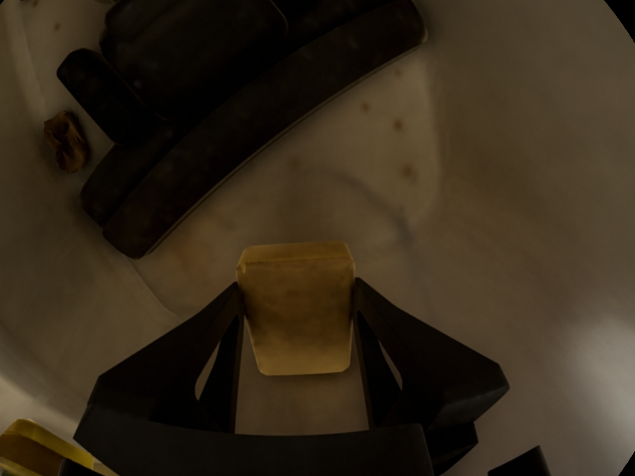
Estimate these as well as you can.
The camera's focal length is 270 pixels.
The spot at (60, 363) — depth? Answer in a sentence.
Answer: Along the camera's viewing axis, the spot at (60, 363) is 7.7 centimeters out.
Could you tell me how far apart the spot at (477, 347) and the black vacuum floor nozzle at (189, 128) really are? Answer in a sentence.
Answer: The direct distance between the spot at (477, 347) and the black vacuum floor nozzle at (189, 128) works out to 19.5 centimeters.
Give the depth of the black vacuum floor nozzle at (189, 128) relative to the camera. Answer in a sentence.
Answer: Looking through the camera, the black vacuum floor nozzle at (189, 128) is about 12.1 centimeters away.
Which object, the spot at (569, 159) or the spot at (477, 347), has more distance to the camera? Answer in a sentence.
Answer: Given the spot at (569, 159) and the spot at (477, 347), the farther one from the lens is the spot at (477, 347).
If I'm looking through this camera, how far away is the spot at (326, 355)? Answer in a sentence.
Answer: Judging by eye, the spot at (326, 355) is 12.2 centimeters from the camera.
